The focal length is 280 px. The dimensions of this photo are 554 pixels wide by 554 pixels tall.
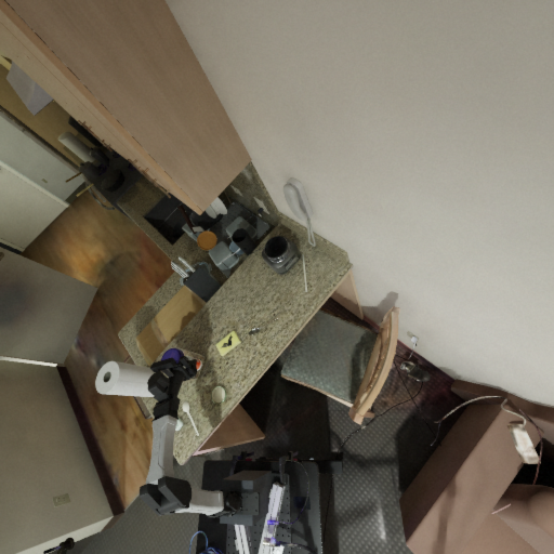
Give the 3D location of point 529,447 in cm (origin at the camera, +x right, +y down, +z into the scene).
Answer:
(96.8, 65.3, 107.5)

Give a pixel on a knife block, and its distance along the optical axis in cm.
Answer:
[209, 287], 157.8 cm

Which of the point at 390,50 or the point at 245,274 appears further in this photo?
the point at 245,274

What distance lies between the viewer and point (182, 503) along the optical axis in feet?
2.645

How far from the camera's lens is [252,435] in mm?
1919

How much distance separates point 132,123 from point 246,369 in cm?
104.6

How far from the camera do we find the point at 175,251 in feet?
6.412

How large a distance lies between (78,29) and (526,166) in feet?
3.133

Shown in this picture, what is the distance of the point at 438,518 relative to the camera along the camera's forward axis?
109.5cm

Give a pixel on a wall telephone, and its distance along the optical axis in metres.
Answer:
(305, 208), 1.122 metres

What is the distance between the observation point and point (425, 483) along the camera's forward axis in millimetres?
1376

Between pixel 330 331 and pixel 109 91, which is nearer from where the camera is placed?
pixel 109 91

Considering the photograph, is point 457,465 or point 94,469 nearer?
point 457,465

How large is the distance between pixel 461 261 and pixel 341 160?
41.0 centimetres

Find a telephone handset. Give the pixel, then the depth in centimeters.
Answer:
[290, 194], 102.9 centimeters

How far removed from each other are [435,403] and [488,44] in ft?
6.510

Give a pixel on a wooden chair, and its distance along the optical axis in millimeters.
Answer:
[338, 353], 1511 millimeters

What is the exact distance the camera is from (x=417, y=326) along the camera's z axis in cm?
141.8

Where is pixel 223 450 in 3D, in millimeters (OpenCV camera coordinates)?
(-407, 1319, 2132)

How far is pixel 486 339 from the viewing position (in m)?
0.990

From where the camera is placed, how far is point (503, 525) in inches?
46.66
